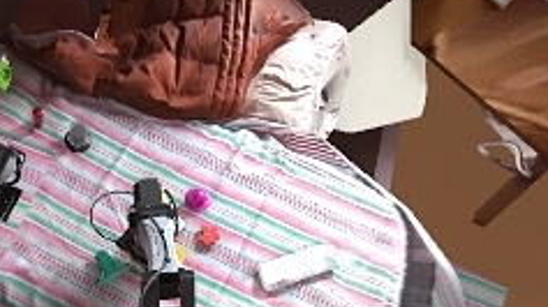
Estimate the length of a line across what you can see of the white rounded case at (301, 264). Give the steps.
Actual size ≈ 17.3 cm
Edges: (261, 278), (335, 254)
Size in pixels = sqrt((335 - 261)^2 + (278 - 254)^2) = 78 px
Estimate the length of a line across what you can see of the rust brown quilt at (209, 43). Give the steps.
Actual size ≈ 40.8 cm
Edges: (99, 24), (270, 54)
Size in pixels = sqrt((270 - 99)^2 + (54 - 24)^2) = 174 px
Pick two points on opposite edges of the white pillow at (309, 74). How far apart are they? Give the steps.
Actual size ≈ 20.3 cm
Edges: (268, 60), (344, 86)
Size in pixels = sqrt((344 - 268)^2 + (86 - 60)^2) = 80 px
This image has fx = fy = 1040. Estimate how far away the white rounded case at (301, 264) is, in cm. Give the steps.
Distance = focal length * actual size / size in pixels = 1040 * 17.3 / 78 = 230.7 cm
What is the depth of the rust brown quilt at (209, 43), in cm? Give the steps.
Distance = focal length * actual size / size in pixels = 1040 * 40.8 / 174 = 243.9 cm
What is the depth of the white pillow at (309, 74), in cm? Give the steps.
Distance = focal length * actual size / size in pixels = 1040 * 20.3 / 80 = 263.9 cm
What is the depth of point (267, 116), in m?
2.417
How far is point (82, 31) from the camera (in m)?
2.465
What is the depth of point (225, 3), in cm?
240.4
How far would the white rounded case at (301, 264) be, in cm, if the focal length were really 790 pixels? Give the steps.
Distance = focal length * actual size / size in pixels = 790 * 17.3 / 78 = 175.2 cm
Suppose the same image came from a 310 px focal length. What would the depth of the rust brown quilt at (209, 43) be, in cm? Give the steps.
Distance = focal length * actual size / size in pixels = 310 * 40.8 / 174 = 72.7 cm
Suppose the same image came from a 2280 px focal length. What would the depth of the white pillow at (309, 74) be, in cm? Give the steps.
Distance = focal length * actual size / size in pixels = 2280 * 20.3 / 80 = 578.5 cm
